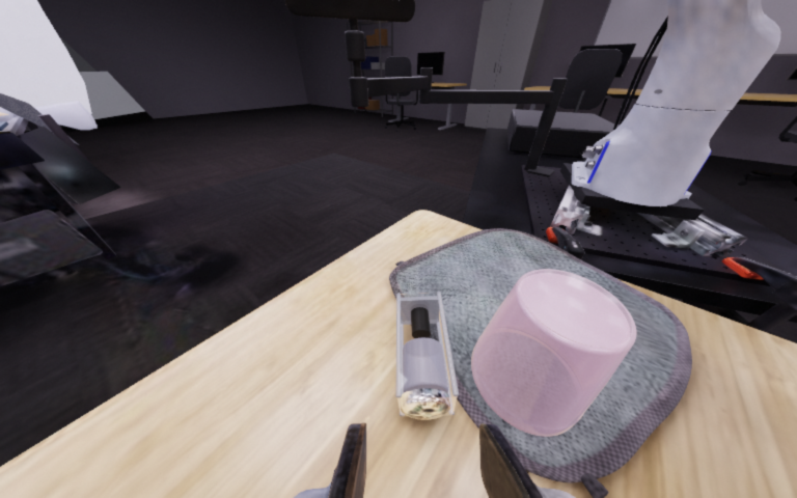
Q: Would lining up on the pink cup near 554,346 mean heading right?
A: yes
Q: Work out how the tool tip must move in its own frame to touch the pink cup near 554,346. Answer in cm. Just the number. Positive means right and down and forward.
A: (6.3, -3.7, 0.9)
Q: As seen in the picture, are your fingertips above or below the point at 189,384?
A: below
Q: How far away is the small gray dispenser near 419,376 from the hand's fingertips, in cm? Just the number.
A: 4.5
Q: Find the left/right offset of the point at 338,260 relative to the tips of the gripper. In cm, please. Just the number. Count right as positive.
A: -8.3
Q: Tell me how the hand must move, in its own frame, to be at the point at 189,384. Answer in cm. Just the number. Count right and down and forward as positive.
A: (-16.4, 1.1, 7.6)
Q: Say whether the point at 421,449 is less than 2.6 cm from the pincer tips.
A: no
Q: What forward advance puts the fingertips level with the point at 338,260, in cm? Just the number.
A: 18.2
